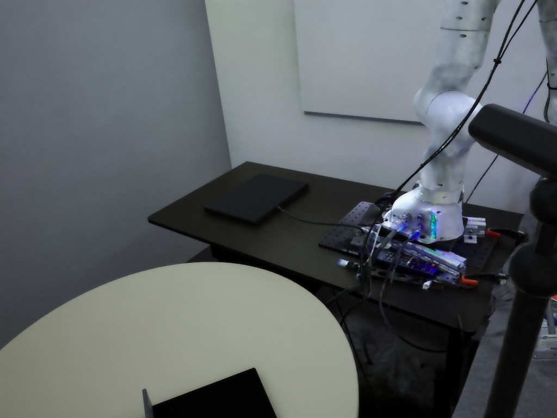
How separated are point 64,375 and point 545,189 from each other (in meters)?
1.076

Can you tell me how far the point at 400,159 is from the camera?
202.8cm

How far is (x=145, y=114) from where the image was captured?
2.188 m

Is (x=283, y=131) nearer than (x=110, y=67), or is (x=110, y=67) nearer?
(x=110, y=67)

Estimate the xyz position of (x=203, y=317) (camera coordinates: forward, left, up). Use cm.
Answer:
(114.0, 19.7, -28.7)

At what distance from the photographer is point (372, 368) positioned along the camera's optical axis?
5.880 ft

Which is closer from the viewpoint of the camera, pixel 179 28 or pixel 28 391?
pixel 28 391

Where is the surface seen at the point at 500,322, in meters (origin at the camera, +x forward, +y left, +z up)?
(0.985, -0.507, -0.259)

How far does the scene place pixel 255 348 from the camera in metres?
1.026

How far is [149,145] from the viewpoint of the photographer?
2.246 metres

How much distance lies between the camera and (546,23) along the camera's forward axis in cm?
93.7

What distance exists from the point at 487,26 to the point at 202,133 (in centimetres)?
182.4

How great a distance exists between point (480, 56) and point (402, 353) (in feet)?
4.276

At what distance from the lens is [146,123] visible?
2.203 metres

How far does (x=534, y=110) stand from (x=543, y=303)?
5.029ft

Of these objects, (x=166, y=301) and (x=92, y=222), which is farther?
(x=92, y=222)

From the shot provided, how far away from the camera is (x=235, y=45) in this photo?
2332 millimetres
